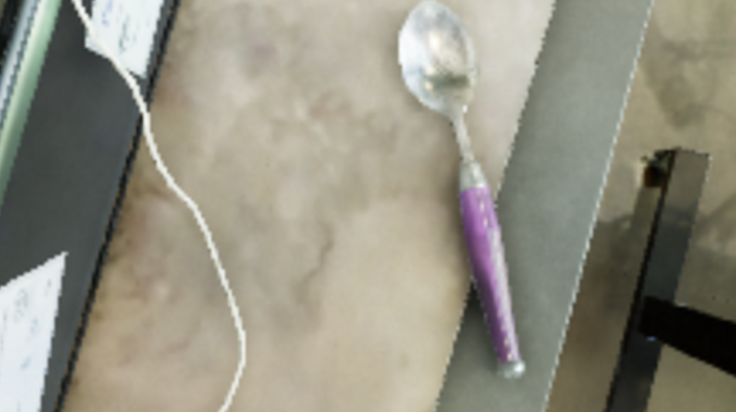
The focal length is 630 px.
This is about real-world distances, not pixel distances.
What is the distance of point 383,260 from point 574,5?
0.15 meters

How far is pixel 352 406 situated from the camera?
0.29 metres

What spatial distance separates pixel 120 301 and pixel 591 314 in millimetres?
1005

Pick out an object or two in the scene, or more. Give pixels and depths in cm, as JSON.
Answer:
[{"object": "black airpot rack", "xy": [1, 308], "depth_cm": 21.1}, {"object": "purple handled utensil", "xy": [420, 45], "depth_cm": 28.4}]

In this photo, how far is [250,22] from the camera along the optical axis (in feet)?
0.95

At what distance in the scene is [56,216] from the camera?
23.2cm

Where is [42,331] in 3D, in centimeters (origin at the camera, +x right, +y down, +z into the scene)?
(-12.8, 4.9, 24.7)

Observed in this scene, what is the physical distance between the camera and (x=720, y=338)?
818 millimetres

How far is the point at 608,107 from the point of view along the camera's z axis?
0.29m

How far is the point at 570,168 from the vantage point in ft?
0.95

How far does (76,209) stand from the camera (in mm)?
247

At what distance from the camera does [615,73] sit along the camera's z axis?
291 millimetres

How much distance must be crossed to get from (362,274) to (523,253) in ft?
0.24

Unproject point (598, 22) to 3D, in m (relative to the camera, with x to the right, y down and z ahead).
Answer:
(0.106, -0.085, 0.291)

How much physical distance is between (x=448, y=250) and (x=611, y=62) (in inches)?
4.52
